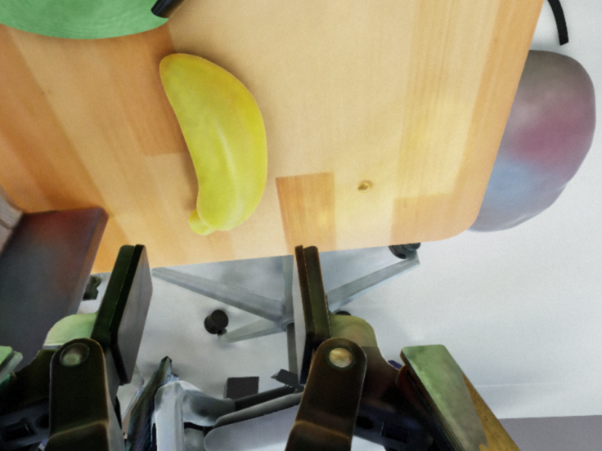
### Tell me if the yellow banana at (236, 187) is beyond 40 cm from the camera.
no

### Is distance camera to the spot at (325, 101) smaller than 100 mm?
no

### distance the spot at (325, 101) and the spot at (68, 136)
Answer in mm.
117 mm

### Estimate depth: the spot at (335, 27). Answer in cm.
18.2 cm

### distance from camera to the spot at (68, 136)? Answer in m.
0.209 m

